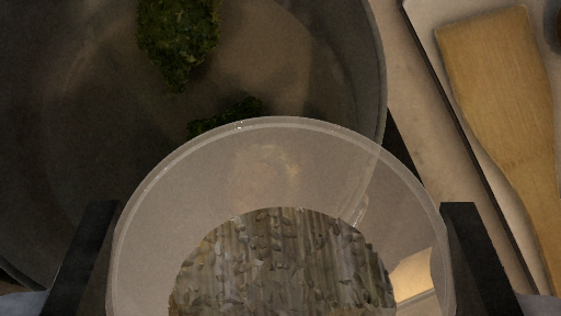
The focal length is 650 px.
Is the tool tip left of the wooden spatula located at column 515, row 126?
Yes.

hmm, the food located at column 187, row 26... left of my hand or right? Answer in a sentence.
I'd say left.

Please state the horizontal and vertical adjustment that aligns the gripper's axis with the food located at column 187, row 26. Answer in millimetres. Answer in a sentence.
Go 50 millimeters left and 29 millimeters down.

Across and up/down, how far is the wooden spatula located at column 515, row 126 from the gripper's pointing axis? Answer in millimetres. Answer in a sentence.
It's 152 millimeters right and 107 millimeters down in the gripper's frame.

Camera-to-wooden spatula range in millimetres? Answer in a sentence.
The depth is 416 millimeters.

